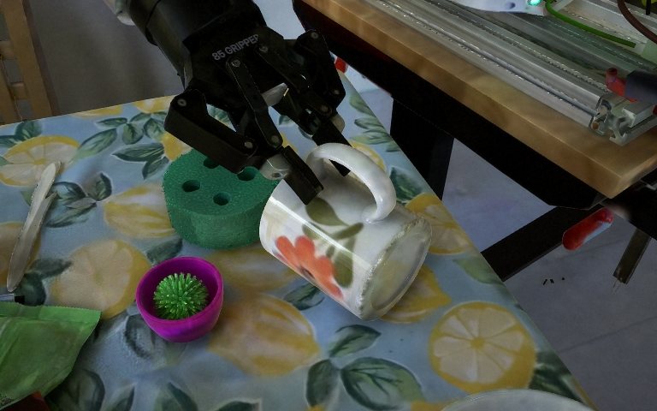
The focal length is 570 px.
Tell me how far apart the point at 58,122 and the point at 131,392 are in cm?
34.1

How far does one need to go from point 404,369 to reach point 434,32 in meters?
0.469

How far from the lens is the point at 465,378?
385 millimetres

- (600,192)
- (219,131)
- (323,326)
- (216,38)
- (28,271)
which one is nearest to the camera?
(219,131)

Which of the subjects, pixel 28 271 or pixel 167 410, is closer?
pixel 167 410

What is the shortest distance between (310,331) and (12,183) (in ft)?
1.046

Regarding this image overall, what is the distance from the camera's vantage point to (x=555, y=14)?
2.142ft

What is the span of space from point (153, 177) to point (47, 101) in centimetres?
47.2

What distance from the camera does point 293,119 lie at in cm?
40.7

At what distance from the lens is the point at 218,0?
14.28 inches

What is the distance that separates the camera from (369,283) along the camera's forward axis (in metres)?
0.366

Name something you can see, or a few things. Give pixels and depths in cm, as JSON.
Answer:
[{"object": "white mug", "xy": [364, 229], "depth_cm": 37.4}, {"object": "green spiky ball", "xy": [184, 300], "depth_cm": 39.2}, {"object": "knife", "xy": [26, 241], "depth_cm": 46.5}]

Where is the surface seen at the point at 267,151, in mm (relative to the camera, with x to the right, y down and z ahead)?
(-39, -35, 366)

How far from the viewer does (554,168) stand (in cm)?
60.7

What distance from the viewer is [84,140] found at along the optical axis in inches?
22.51

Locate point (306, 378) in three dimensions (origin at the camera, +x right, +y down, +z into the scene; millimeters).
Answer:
(-15, 116, 383)

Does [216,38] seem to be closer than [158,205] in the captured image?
Yes

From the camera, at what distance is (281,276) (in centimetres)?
44.8
